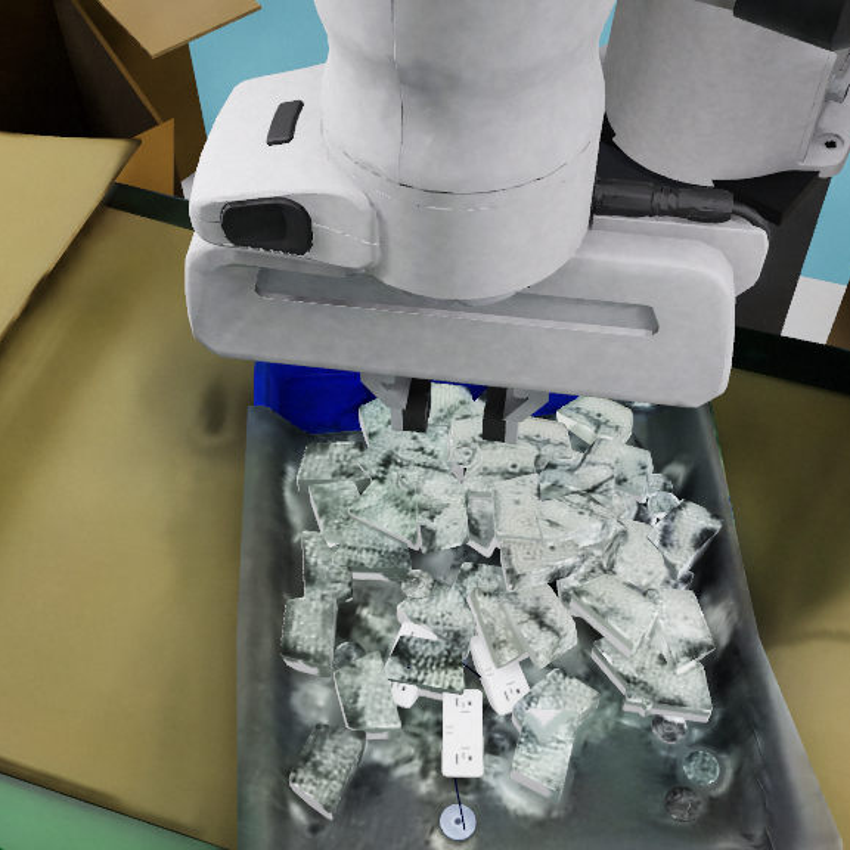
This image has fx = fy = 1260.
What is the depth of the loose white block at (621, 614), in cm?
58.4
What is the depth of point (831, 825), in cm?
52.9
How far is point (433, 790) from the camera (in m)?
0.57
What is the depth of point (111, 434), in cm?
70.9
